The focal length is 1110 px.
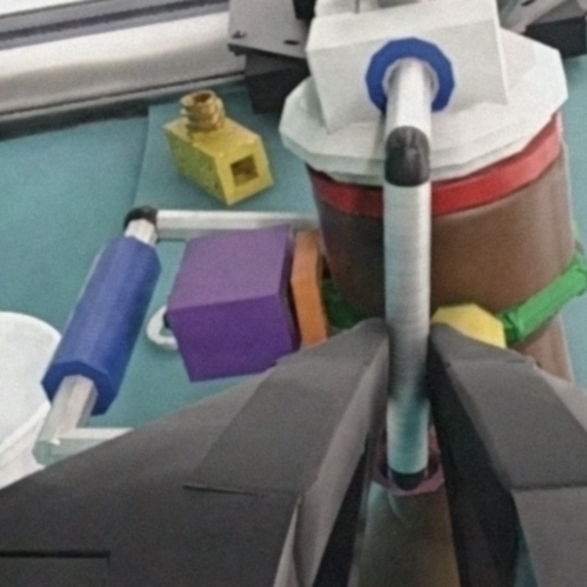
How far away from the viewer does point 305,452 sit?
0.100m

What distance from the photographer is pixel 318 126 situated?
0.571 feet

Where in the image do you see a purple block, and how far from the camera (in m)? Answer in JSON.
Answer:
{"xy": [223, 325], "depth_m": 0.197}

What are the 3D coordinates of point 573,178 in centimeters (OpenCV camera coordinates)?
(13.1, -5.4, 51.2)

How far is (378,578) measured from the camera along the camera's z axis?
226 millimetres

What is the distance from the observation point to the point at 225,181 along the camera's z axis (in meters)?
0.552

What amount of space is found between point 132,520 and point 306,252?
0.386ft

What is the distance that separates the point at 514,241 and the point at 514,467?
0.087 meters

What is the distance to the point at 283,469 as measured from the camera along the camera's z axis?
0.096 metres

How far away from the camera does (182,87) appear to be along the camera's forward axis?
656mm

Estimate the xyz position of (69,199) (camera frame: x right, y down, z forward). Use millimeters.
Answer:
(-113, -47, 601)

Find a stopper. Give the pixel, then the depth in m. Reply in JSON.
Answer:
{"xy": [334, 115], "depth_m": 0.170}

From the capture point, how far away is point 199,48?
758 mm

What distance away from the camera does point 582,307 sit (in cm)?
42.9

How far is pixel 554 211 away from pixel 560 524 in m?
0.103
